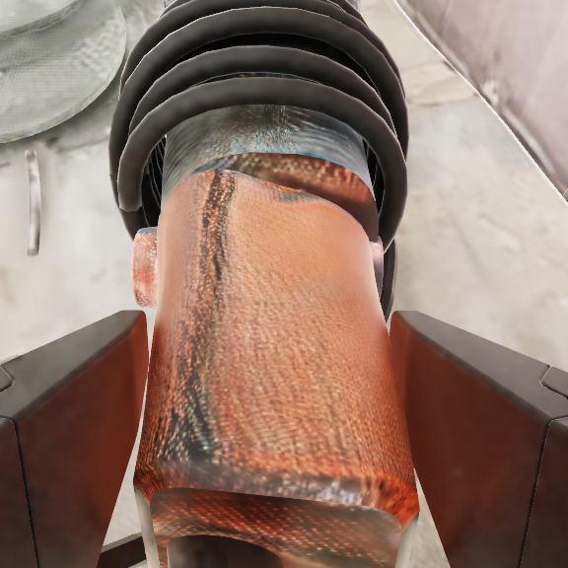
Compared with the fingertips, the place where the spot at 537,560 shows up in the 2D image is lower.
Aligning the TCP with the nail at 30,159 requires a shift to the left.
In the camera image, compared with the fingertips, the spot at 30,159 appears higher.
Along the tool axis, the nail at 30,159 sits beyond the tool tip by 6.2 inches.
